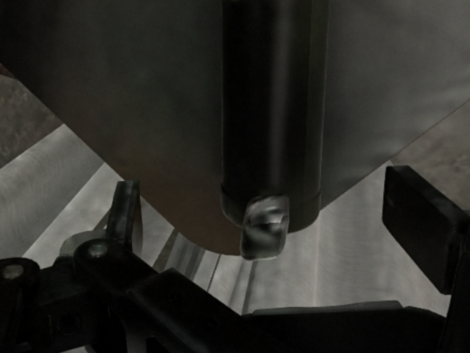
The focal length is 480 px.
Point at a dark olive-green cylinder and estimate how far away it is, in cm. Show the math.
Pixel: (292, 43)
Endpoints: (221, 39), (328, 39)
Size in the image = 328 - 221 = 107 px
True size ≈ 3.7 cm
Depth = focal length · true size / size in the image = 480 · 3.7 / 107 = 16.6 cm
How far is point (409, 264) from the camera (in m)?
0.742
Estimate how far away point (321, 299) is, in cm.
62.5
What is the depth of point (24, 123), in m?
1.426
